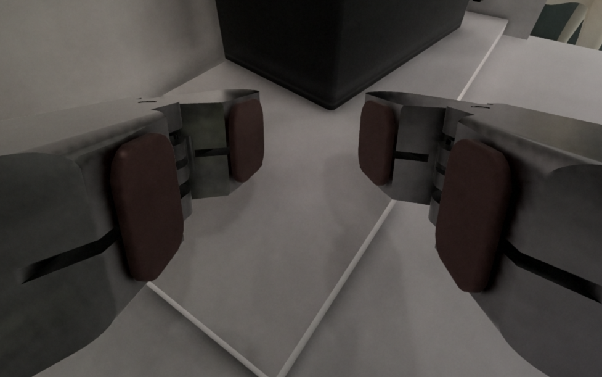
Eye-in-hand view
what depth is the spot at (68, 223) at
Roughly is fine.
5 cm
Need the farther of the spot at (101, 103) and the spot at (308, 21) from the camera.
the spot at (308, 21)
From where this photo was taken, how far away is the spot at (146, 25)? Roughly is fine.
22 cm
